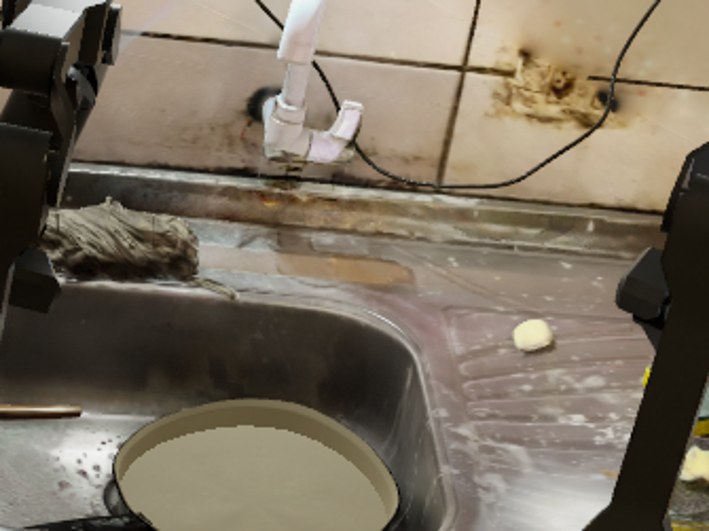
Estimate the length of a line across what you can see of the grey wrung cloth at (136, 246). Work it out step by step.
Actual span ≈ 5.7 cm
Edge pixels: (132, 278), (141, 211)
Span in pixels = √((141 - 132)² + (278 - 211)²) = 68 px
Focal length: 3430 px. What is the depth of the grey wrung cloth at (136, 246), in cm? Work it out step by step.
Depth = focal length × actual span / span in pixels = 3430 × 5.7 / 68 = 287.5 cm
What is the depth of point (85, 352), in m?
2.837
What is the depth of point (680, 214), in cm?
231.5
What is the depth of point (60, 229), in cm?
279.8
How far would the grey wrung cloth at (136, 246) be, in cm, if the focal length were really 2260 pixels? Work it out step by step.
Depth = focal length × actual span / span in pixels = 2260 × 5.7 / 68 = 189.4 cm
